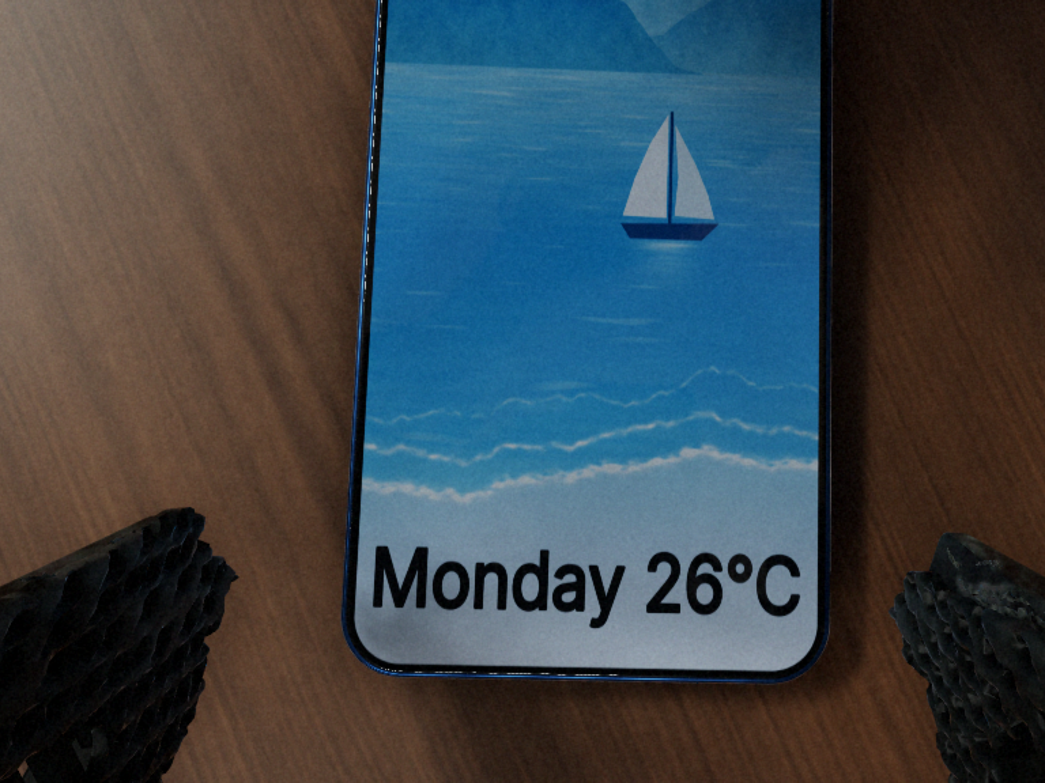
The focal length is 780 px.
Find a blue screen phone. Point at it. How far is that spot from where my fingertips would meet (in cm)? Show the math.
Where the fingertips would meet: pixel (566, 564), depth ≈ 9.9 cm
Blue screen phone: pixel (674, 465), depth ≈ 12.5 cm
Ahead = object depth − fingertip depth = 12.5 − 9.9 = 2.6 cm
Right of the fingertips ≈ 1.5 cm
Down from the fingertips ≈ -1.0 cm
Straight-line distance = √(ahead² + right² + down²) = √(2.6² + 1.5² + (-1.0)²) = 3.2 cm
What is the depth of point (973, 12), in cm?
14.5
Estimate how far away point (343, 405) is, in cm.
13.2
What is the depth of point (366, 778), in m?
0.127
